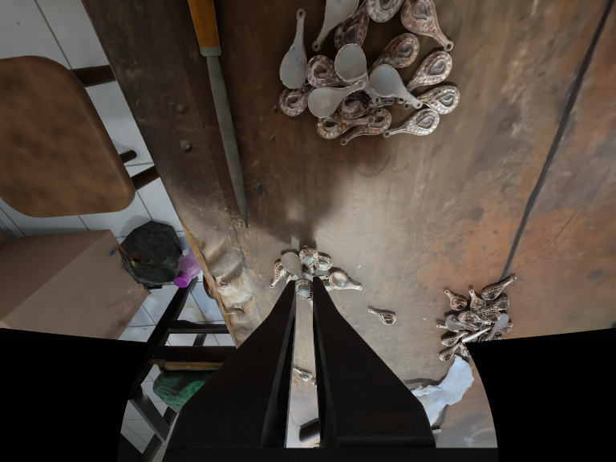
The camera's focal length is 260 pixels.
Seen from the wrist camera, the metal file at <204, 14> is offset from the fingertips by 3.2 cm left.
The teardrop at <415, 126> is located 8.9 cm from the end effector's fingertips.
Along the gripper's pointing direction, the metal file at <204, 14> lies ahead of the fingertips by 1.9 cm.
